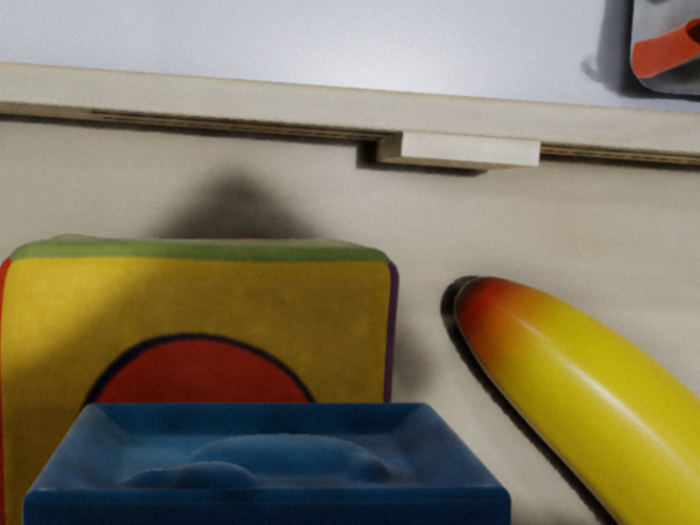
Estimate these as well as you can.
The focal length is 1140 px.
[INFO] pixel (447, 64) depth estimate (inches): 11.8
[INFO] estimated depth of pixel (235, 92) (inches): 9.6
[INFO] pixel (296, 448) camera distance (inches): 6.0
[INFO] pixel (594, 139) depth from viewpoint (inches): 9.9
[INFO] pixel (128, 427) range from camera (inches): 6.7
